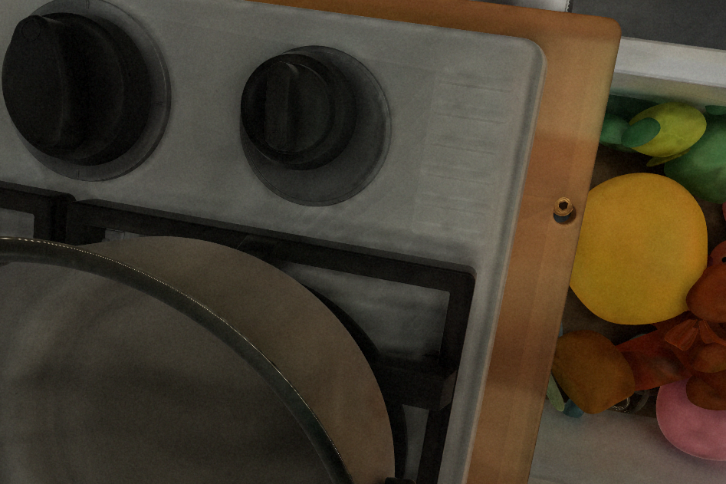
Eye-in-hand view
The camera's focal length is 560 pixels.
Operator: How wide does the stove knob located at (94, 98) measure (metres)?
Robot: approx. 0.047 m
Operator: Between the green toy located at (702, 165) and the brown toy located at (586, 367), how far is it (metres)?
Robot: approx. 0.096 m
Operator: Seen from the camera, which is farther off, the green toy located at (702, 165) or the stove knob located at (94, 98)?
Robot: the green toy
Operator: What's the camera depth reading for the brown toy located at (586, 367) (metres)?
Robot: approx. 0.243 m
